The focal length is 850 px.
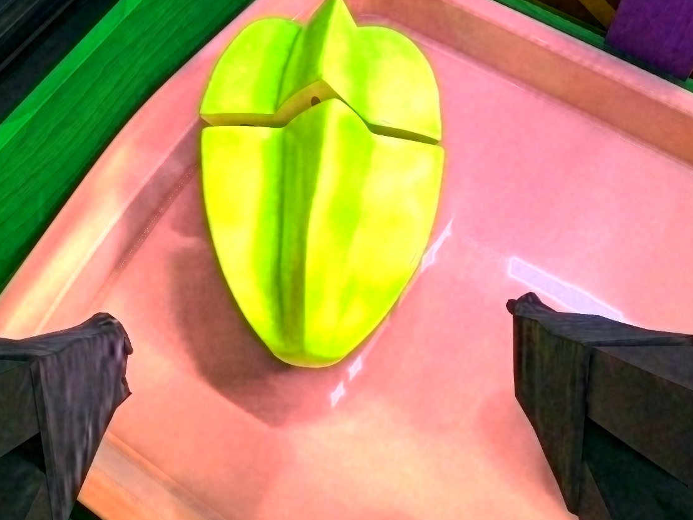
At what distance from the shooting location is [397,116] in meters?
0.17

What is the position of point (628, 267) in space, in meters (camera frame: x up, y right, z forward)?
(-0.002, 0.064, 0.193)

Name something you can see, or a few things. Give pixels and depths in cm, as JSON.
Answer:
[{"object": "green starfruit", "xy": [314, 255], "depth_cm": 15.4}]

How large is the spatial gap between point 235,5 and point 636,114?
0.346ft

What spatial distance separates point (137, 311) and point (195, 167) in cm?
3.8

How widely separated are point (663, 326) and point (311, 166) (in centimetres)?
8.8

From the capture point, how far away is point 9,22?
0.29m

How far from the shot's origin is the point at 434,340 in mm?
186

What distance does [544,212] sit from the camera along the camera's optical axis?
199mm

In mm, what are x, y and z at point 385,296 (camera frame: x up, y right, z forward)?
(-7, 7, 164)

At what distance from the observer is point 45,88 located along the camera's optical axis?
17.6 centimetres

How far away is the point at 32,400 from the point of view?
0.10m

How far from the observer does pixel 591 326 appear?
0.11 metres

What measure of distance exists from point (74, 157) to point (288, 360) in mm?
72

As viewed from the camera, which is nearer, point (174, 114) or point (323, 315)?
point (323, 315)

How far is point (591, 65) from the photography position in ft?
0.67

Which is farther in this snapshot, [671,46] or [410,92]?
[671,46]

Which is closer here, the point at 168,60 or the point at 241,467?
the point at 241,467
